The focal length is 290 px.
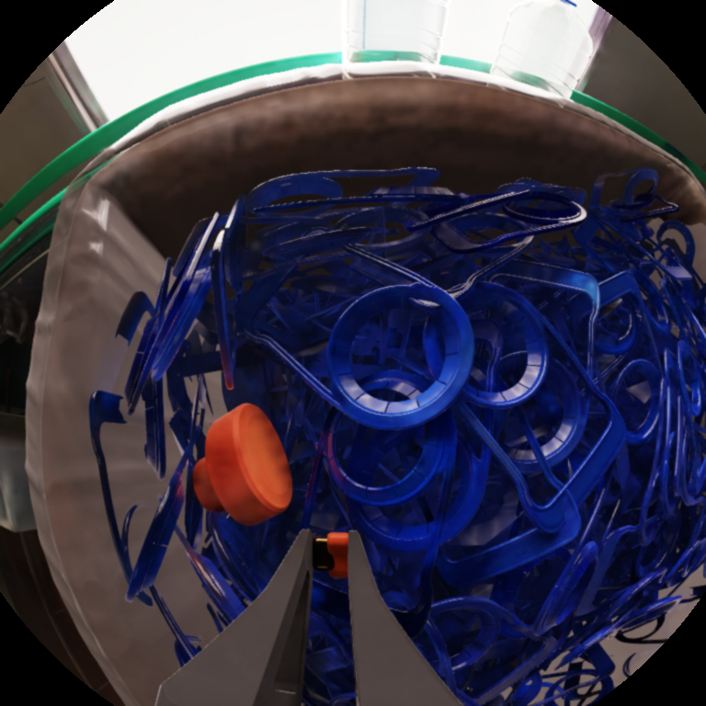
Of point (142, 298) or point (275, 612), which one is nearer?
point (275, 612)

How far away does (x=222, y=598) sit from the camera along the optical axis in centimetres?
6.9

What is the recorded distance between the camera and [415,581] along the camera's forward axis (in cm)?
11.1

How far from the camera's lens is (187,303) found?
0.097 metres

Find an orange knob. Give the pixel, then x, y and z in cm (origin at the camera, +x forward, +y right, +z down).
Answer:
(250, 487), at (10.3, -4.1, 5.3)

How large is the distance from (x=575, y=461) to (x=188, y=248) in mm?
258

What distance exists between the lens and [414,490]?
10.4cm

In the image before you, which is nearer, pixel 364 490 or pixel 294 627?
pixel 294 627

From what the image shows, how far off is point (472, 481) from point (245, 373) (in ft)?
0.757

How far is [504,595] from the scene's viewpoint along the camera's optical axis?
3.81 inches

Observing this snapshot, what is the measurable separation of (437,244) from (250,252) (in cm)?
13.2

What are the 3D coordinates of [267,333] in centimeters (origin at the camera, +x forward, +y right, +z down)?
(17.1, -5.2, -1.2)

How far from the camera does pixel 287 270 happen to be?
150 mm

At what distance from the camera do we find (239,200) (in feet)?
0.427

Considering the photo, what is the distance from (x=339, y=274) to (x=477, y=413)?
0.439ft

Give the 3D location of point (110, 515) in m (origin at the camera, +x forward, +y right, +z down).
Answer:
(0.081, -0.103, 0.069)

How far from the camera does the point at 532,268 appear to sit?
14.5 cm

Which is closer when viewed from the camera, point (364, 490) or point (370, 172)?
point (364, 490)
